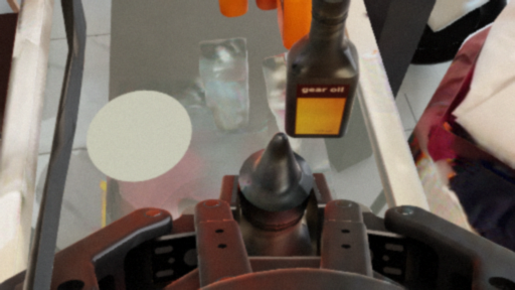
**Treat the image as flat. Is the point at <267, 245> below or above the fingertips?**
Below.

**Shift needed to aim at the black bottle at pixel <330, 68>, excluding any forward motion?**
0.048 m right, 0.036 m up.

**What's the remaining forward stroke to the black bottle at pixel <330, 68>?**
0.174 m.

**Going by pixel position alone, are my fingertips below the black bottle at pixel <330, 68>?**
Yes.

